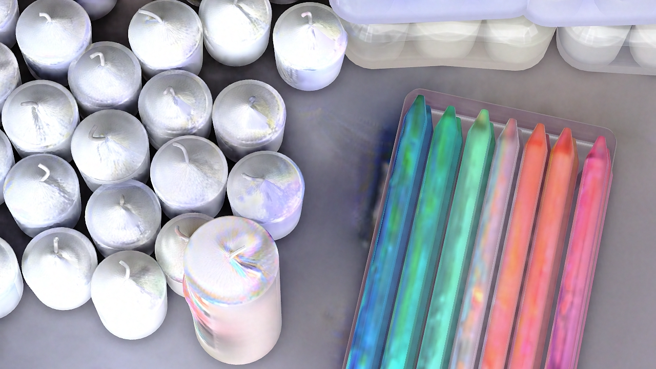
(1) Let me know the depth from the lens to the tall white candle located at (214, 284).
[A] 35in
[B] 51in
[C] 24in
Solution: [A]
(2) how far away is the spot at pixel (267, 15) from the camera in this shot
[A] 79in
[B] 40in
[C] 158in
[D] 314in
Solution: [B]
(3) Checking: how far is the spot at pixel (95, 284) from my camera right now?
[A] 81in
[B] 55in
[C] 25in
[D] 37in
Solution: [D]
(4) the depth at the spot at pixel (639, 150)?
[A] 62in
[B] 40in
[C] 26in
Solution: [B]
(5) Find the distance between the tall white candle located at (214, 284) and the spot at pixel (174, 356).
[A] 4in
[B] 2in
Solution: [A]
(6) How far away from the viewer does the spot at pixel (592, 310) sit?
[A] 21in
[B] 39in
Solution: [B]
